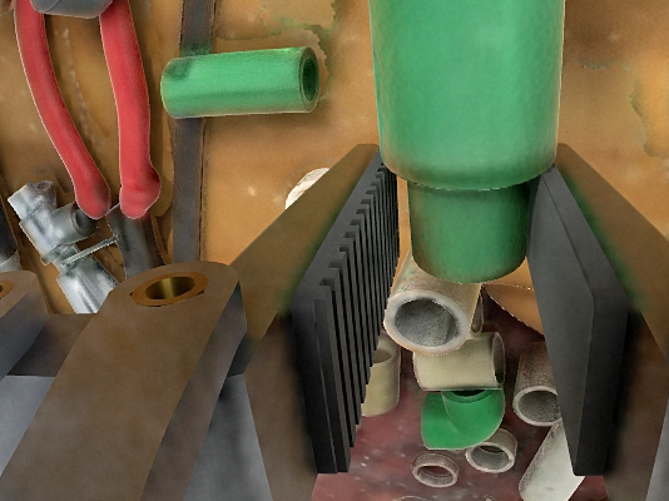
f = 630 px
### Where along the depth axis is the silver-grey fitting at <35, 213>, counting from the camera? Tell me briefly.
It's roughly 26.7 centimeters from the lens.

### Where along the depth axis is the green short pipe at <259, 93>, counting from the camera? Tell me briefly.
It's roughly 19.4 centimeters from the lens.

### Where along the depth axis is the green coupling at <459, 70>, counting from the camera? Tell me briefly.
It's roughly 7.7 centimeters from the lens.

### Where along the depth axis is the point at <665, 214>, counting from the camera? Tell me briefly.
It's roughly 18.9 centimeters from the lens.

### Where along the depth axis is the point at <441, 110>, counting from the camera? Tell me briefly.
It's roughly 8.1 centimeters from the lens.

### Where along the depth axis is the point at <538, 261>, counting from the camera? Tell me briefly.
It's roughly 9.2 centimeters from the lens.

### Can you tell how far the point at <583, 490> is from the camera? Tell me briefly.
Roughly 30.3 centimeters from the viewpoint.

